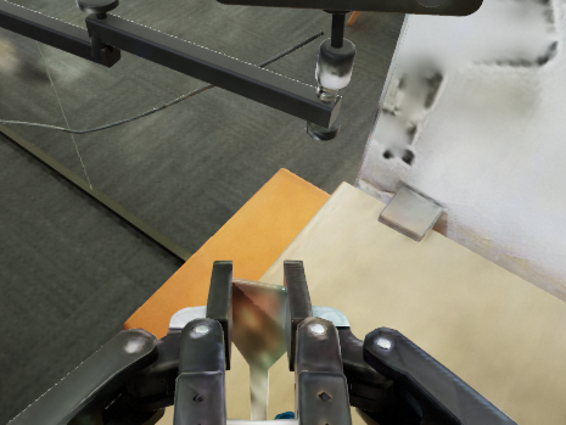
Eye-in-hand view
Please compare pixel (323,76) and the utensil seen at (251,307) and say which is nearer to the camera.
utensil seen at (251,307)
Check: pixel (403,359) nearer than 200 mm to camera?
yes
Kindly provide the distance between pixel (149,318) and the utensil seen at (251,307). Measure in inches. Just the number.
21.7
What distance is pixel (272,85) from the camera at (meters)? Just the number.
0.386
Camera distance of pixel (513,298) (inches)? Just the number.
19.7
